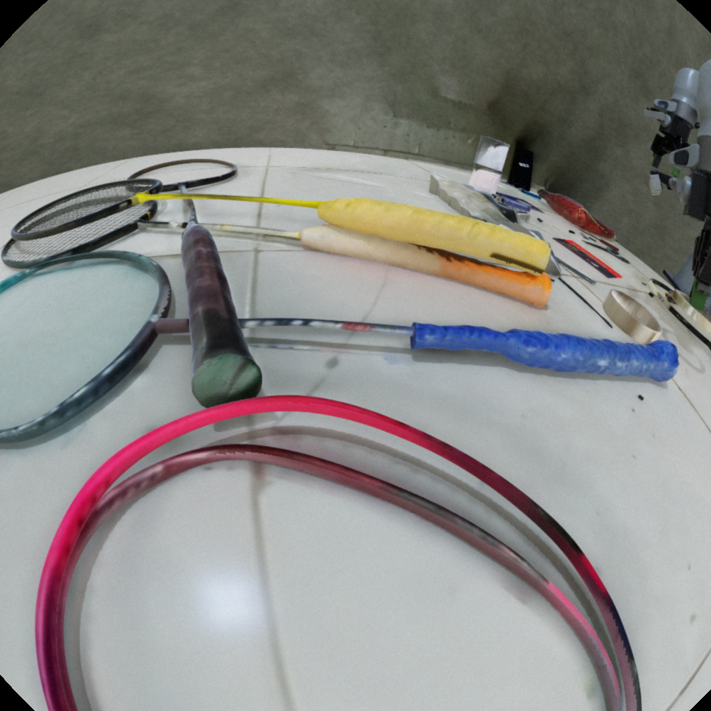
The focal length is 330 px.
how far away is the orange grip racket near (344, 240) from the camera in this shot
Approx. 0.272 m.
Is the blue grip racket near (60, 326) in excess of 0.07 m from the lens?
Yes.
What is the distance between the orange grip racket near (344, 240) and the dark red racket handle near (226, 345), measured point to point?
Approx. 0.180 m.
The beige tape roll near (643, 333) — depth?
Approx. 0.265 m.
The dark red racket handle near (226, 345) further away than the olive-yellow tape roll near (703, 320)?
No.
